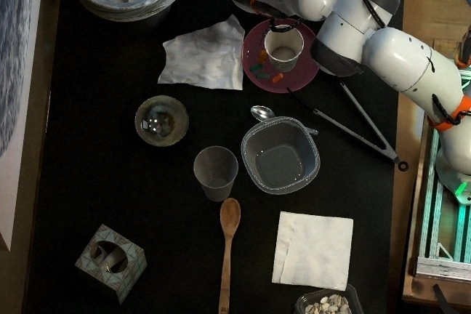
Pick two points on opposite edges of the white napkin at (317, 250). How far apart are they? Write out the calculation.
Real size ≈ 16.6 cm
Opposite edges: (276, 247), (350, 254)
Apparent size = √((350 - 276)² + (254 - 247)²) = 74 px
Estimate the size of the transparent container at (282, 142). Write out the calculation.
Real size ≈ 17.6 cm
Opposite edges: (263, 121), (297, 189)
Apparent size = √((297 - 263)² + (189 - 121)²) = 76 px
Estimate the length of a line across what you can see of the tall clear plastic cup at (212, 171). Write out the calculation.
Real size ≈ 9.6 cm
Opposite edges: (193, 165), (234, 179)
Apparent size = √((234 - 193)² + (179 - 165)²) = 43 px
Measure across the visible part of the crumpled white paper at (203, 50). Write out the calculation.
Real size ≈ 17.8 cm
Opposite edges: (165, 48), (241, 52)
Apparent size = √((241 - 165)² + (52 - 48)²) = 76 px
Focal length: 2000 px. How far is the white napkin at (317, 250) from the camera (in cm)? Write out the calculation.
Depth = focal length · real size / apparent size = 2000 · 16.6 / 74 = 448.6 cm
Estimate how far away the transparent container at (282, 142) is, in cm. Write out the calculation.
Depth = focal length · real size / apparent size = 2000 · 17.6 / 76 = 463.2 cm
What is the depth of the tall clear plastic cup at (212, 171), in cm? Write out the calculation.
Depth = focal length · real size / apparent size = 2000 · 9.6 / 43 = 446.5 cm
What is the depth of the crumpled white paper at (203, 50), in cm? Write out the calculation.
Depth = focal length · real size / apparent size = 2000 · 17.8 / 76 = 468.4 cm
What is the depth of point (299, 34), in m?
4.509
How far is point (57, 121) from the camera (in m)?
4.593
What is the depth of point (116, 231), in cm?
450.9
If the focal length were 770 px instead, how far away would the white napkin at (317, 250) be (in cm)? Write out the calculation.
Depth = focal length · real size / apparent size = 770 · 16.6 / 74 = 172.7 cm
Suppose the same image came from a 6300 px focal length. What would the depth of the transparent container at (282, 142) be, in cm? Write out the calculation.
Depth = focal length · real size / apparent size = 6300 · 17.6 / 76 = 1458.9 cm
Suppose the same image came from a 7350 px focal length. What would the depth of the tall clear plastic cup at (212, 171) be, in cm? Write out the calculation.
Depth = focal length · real size / apparent size = 7350 · 9.6 / 43 = 1640.9 cm
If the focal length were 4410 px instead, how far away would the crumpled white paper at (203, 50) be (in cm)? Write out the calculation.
Depth = focal length · real size / apparent size = 4410 · 17.8 / 76 = 1032.9 cm
